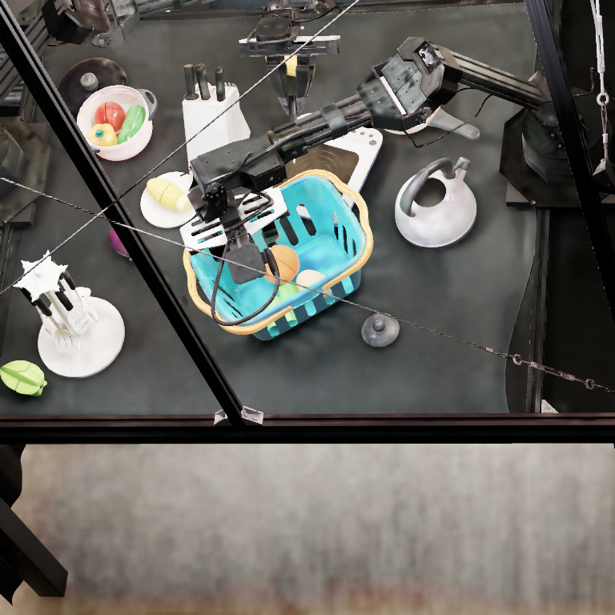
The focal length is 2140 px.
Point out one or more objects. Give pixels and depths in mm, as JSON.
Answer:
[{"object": "white utensil", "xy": [82, 324], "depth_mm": 3200}, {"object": "orange fruit", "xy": [291, 257], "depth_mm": 3212}, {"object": "toy turner", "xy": [61, 333], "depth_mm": 3209}, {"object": "grey disc", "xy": [376, 333], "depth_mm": 3162}, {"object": "kettle", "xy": [435, 209], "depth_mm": 3177}]

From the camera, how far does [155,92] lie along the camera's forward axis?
11.396 ft

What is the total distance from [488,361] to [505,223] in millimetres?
231

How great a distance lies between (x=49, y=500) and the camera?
4.038m

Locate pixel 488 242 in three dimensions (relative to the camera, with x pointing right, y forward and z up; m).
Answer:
(0.270, 3.208, 0.098)

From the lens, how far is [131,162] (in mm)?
3420

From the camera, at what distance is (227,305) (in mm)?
3165

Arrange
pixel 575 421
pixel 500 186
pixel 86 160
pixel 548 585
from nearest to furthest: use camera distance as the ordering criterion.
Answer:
1. pixel 86 160
2. pixel 575 421
3. pixel 500 186
4. pixel 548 585

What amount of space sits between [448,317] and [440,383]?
10.7 cm

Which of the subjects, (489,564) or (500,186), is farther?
(489,564)

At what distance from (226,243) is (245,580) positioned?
3.681ft

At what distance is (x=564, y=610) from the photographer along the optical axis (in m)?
3.714

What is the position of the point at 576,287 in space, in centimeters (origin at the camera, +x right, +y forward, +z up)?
(39.4, 314.1, 2.9)

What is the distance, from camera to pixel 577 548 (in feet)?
12.339

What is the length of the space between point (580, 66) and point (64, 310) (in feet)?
2.889

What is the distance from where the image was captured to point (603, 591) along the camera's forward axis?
371.5 cm

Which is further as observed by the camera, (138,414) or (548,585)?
(548,585)

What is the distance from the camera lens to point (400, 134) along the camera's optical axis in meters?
3.313
